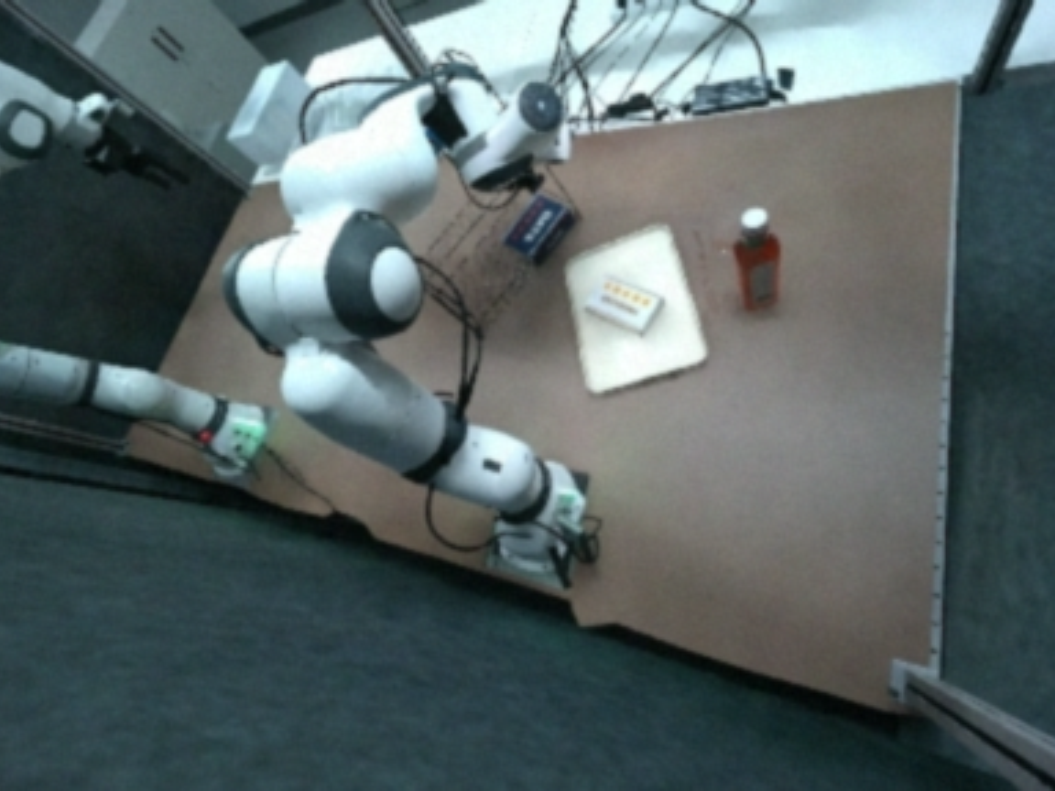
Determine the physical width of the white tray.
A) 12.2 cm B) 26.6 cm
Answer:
B) 26.6 cm
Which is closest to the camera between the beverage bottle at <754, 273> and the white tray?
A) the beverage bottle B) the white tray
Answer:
A) the beverage bottle
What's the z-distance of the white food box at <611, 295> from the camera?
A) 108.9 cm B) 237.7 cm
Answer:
A) 108.9 cm
